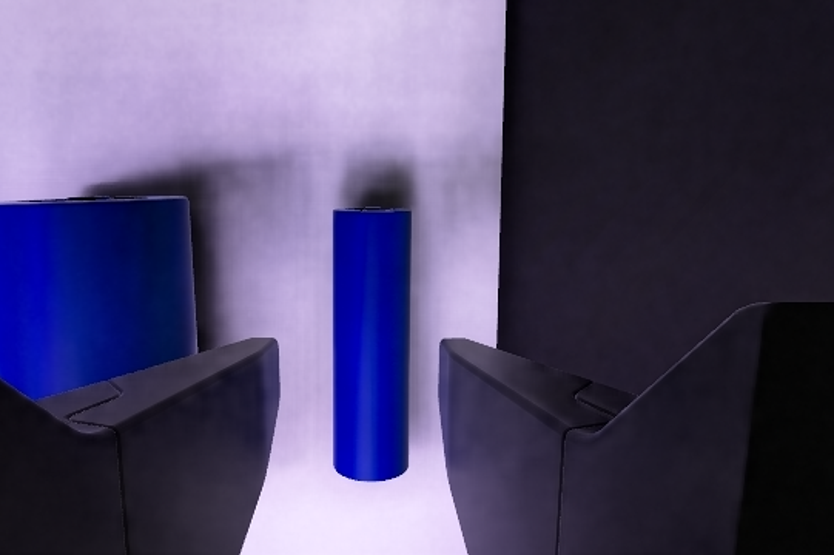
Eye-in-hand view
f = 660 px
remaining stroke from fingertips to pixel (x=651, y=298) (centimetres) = 3
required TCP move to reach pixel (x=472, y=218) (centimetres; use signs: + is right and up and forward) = [2, 2, 3]
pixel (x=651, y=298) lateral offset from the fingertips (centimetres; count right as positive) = 6
